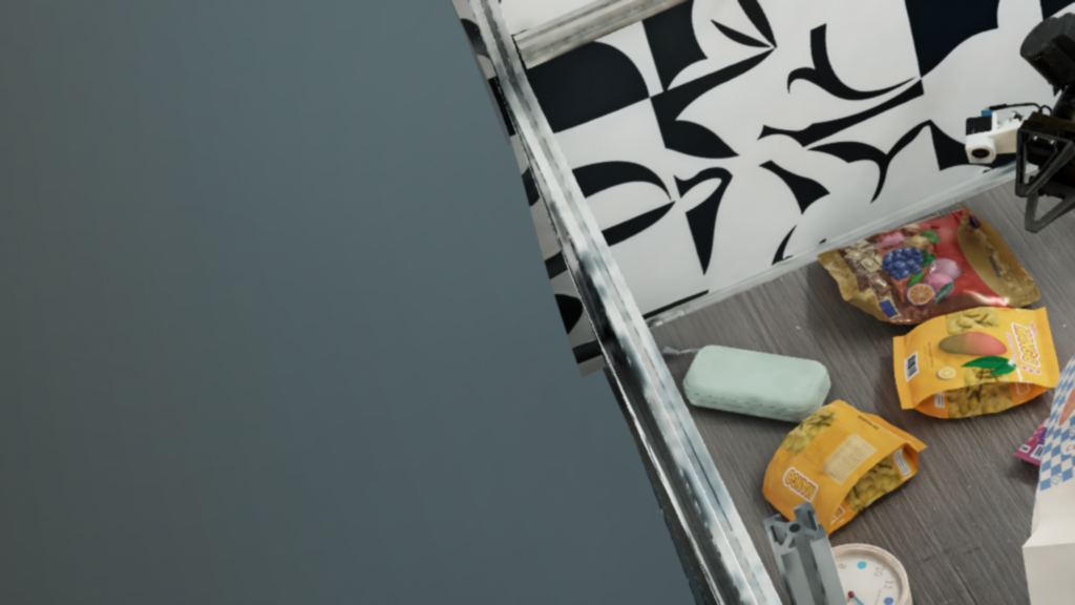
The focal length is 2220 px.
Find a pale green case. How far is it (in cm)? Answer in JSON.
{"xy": [732, 371], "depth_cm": 262.8}
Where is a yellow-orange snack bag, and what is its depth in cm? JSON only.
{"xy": [1018, 343], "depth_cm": 251.7}
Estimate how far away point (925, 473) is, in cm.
249.0
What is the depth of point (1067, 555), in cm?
187.8
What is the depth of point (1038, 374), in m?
2.492
